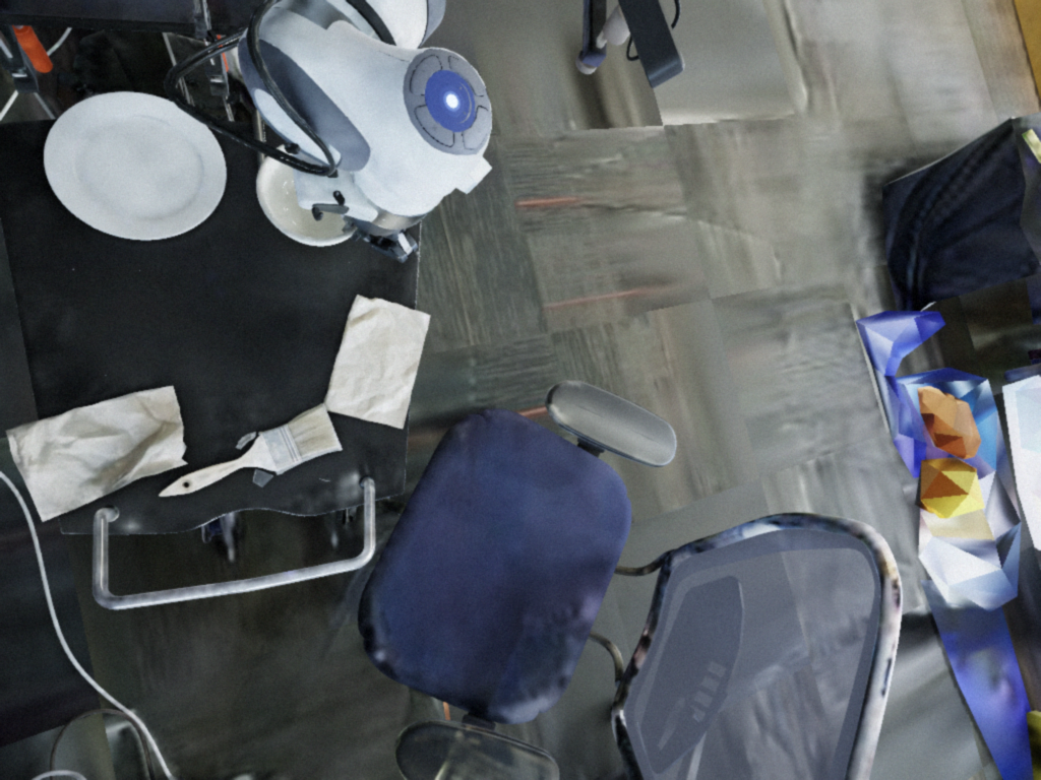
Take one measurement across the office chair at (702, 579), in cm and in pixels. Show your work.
Real size ≈ 79.8 cm
Endpoints: (368, 579), (900, 579)
Size in the image = 900 - 368 = 532 px
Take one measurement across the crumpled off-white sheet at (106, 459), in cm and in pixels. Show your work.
Real size ≈ 10.2 cm
Endpoints: (86, 406), (118, 489)
Size in the image = √((118 - 86)² + (489 - 406)²) = 89 px
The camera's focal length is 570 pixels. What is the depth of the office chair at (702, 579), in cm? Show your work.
Distance = focal length × real size / size in the image = 570 × 79.8 / 532 = 85.5 cm
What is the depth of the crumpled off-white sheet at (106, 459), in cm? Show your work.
Distance = focal length × real size / size in the image = 570 × 10.2 / 89 = 65.3 cm
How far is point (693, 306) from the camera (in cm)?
185.6
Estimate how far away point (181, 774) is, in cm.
122.6
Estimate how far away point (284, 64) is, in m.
0.378
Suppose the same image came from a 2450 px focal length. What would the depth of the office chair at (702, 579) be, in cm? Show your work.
Distance = focal length × real size / size in the image = 2450 × 79.8 / 532 = 367.5 cm
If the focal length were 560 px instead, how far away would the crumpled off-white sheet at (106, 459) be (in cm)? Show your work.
Distance = focal length × real size / size in the image = 560 × 10.2 / 89 = 64.2 cm
